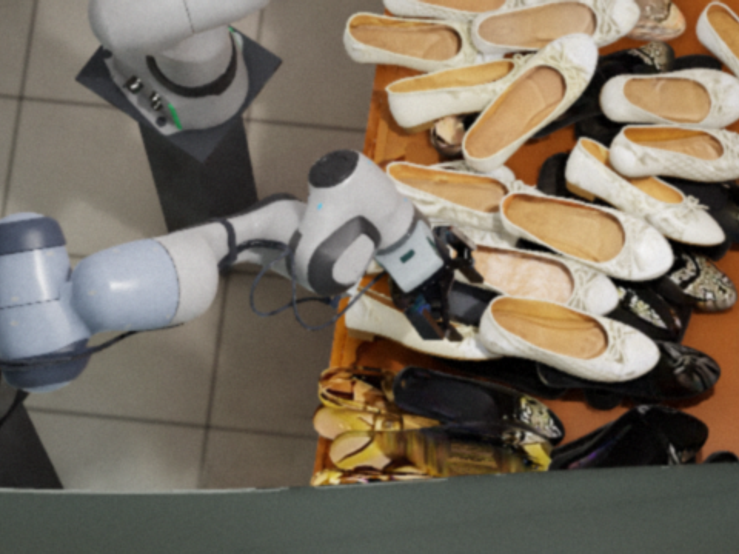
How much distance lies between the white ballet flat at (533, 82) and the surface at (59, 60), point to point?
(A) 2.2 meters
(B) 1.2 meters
(B)

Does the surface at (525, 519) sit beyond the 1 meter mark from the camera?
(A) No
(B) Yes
(B)

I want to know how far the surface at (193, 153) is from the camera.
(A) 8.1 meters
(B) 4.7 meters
(B)

